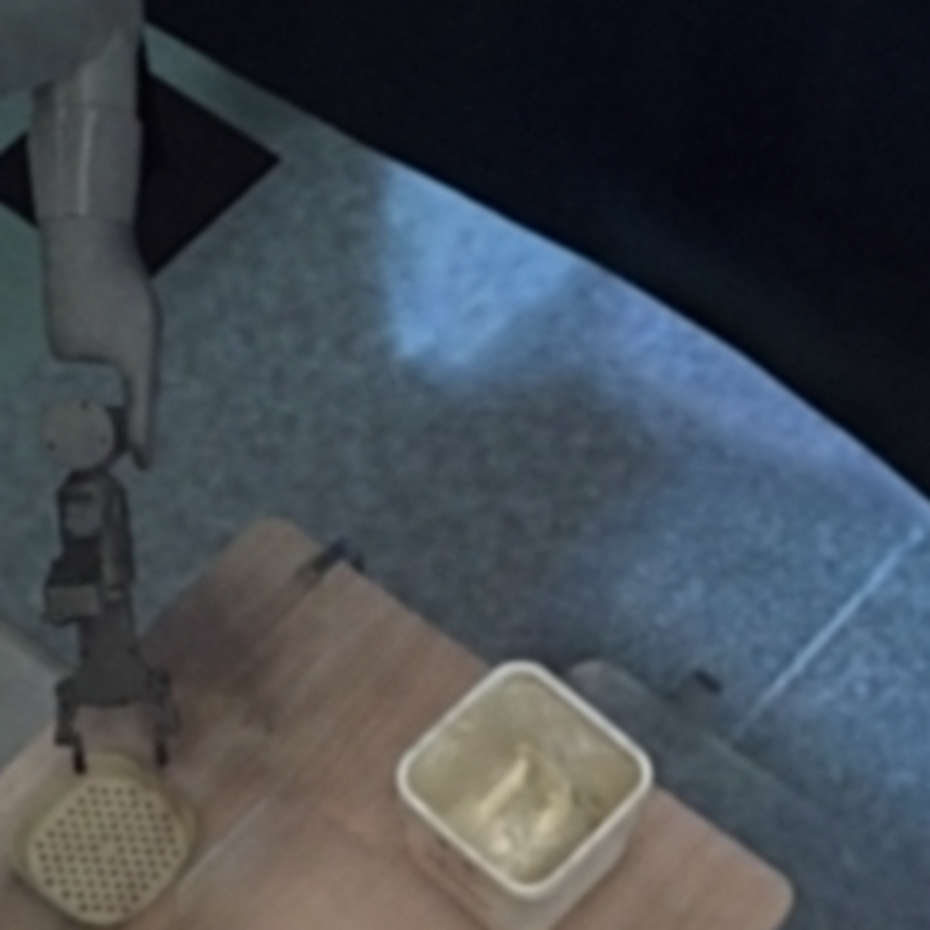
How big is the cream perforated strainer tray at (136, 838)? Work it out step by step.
Real size ≈ 13.6 cm
Opposite edges: (45, 898), (163, 780)
Size in the image = √((163 − 45)² + (898 − 780)²) = 167 px
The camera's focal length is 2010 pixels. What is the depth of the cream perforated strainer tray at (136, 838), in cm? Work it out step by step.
Distance from the camera = focal length × real size / size in the image = 2010 × 13.6 / 167 = 163.7 cm
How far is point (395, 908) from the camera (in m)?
1.67
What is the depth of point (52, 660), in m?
2.13
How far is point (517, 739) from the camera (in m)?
1.70
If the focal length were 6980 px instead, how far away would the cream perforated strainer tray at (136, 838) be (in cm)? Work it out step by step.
Distance from the camera = focal length × real size / size in the image = 6980 × 13.6 / 167 = 568.4 cm
